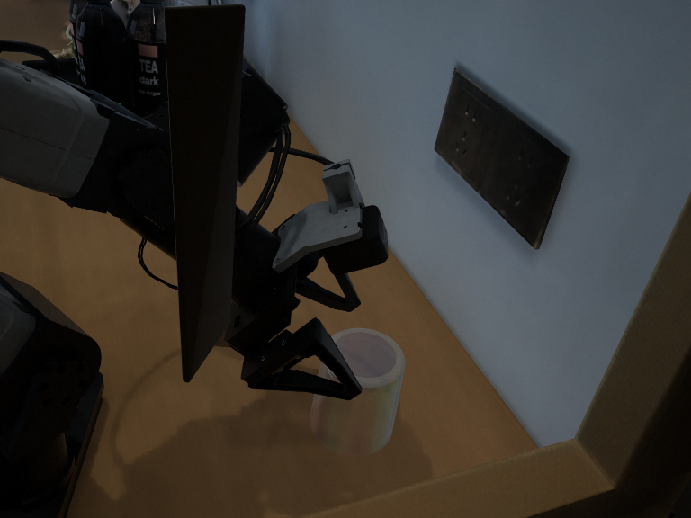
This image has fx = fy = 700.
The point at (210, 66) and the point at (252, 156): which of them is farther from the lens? the point at (252, 156)
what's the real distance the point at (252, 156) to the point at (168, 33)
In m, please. ~0.304 m
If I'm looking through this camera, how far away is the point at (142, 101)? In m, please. ~0.998 m
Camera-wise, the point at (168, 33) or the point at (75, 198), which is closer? the point at (168, 33)
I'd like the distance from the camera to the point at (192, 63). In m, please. ~0.184 m
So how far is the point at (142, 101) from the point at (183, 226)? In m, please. ~0.856 m
